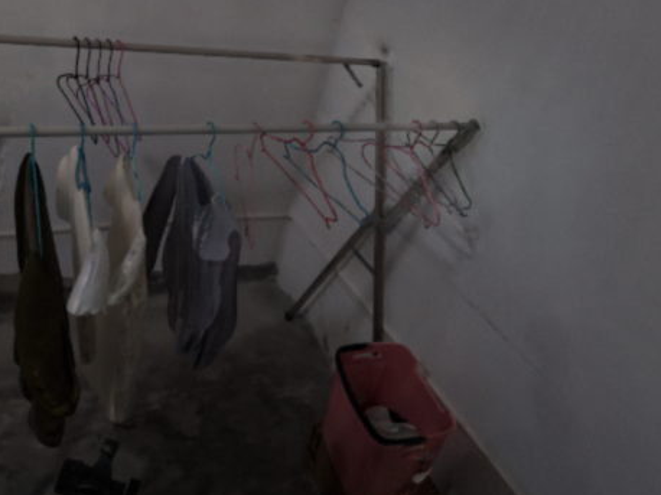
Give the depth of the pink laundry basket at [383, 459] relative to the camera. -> 1.8 m.
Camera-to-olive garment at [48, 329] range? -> 1.2 m.
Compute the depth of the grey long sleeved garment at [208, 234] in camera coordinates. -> 1.4 m.
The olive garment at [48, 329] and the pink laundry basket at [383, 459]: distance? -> 1.0 m.
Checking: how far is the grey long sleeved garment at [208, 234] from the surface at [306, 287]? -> 1.4 m.
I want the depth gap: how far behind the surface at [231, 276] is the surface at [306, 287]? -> 1.3 m.
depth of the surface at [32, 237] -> 1.2 m.
